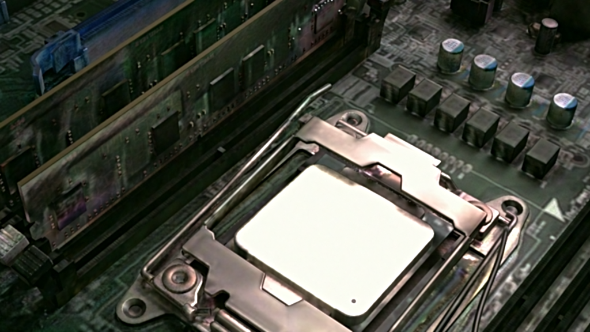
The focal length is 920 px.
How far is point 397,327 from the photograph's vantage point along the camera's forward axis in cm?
22.5

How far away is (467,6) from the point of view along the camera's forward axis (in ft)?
1.066

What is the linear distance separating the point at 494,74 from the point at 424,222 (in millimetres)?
75

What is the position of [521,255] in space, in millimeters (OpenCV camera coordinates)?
(63, 25, 255)

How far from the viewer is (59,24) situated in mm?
322

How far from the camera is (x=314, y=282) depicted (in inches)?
9.26

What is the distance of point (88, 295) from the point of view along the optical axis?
24.1 cm

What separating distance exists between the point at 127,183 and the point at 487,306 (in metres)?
0.103

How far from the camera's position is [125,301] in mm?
238

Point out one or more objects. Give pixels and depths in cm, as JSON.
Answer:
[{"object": "ram module", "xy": [71, 188], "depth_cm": 23.7}]

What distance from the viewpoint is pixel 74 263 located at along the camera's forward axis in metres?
0.234

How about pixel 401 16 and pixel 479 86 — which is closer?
pixel 479 86

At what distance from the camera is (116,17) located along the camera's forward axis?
30.9cm

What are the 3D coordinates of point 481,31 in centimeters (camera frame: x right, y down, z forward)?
(6.6, -4.7, 32.6)

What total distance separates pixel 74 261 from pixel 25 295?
15 mm

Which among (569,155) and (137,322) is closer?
(137,322)

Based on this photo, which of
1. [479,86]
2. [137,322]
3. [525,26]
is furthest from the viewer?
[525,26]

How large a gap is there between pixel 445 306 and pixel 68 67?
148mm
